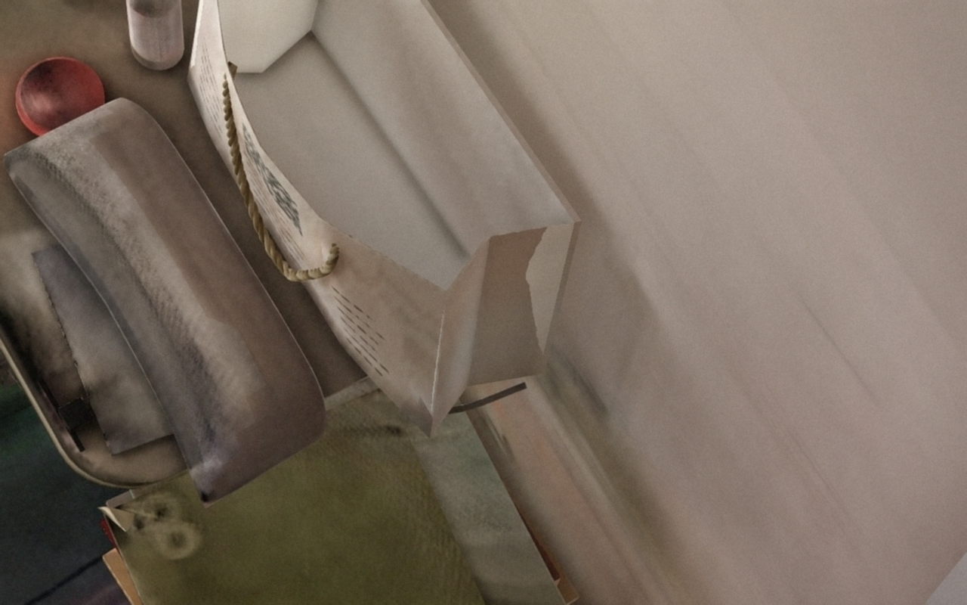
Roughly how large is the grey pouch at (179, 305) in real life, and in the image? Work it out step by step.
Real span ≈ 23.7 cm
Endpoints: (71, 120), (275, 467)
Span in pixels = √((275 - 71)² + (467 - 120)²) = 403 px
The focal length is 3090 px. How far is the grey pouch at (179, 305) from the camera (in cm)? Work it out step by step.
Distance from the camera = focal length · real span / span in pixels = 3090 · 23.7 / 403 = 181.7 cm
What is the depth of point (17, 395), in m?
1.985
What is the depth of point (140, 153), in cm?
178.7
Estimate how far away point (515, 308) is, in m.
1.699
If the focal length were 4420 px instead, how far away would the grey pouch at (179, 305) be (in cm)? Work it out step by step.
Distance from the camera = focal length · real span / span in pixels = 4420 · 23.7 / 403 = 259.9 cm
